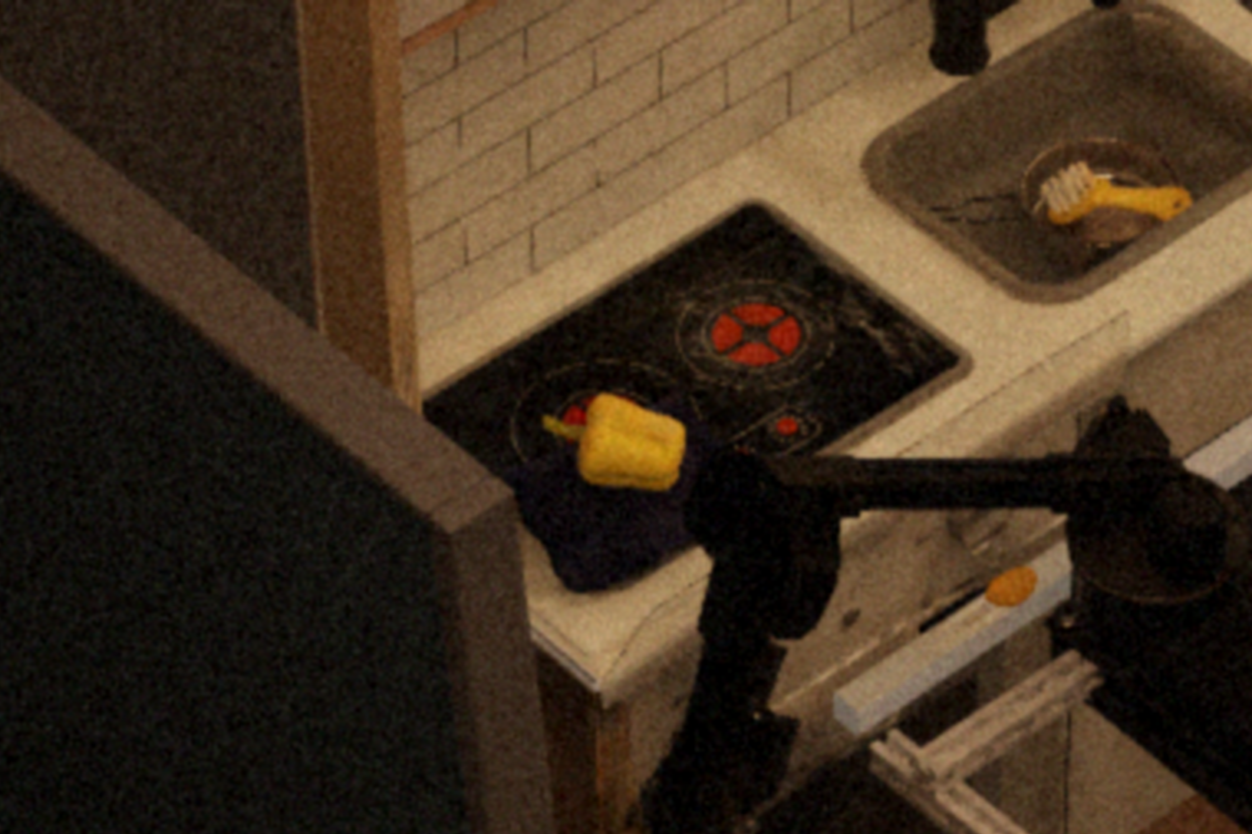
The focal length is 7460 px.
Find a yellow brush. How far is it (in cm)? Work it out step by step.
Position in the image: (1092, 196)
Endpoints: (1041, 193), (1182, 189)
Size in pixels = sqrt((1182 - 1041)**2 + (193 - 189)**2) = 141 px
True size ~ 8.4 cm
Distance from the camera = focal length * true size / size in pixels = 7460 * 8.4 / 141 = 444.4 cm
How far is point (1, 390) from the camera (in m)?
4.02
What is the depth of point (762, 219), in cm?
435.6
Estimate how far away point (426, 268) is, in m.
4.26
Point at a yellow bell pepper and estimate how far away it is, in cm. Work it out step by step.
Position in the image: (650, 436)
Endpoints: (557, 435), (685, 449)
Size in pixels = sqrt((685 - 557)**2 + (449 - 435)**2) = 129 px
True size ~ 7.3 cm
Distance from the camera = focal length * true size / size in pixels = 7460 * 7.3 / 129 = 422.2 cm
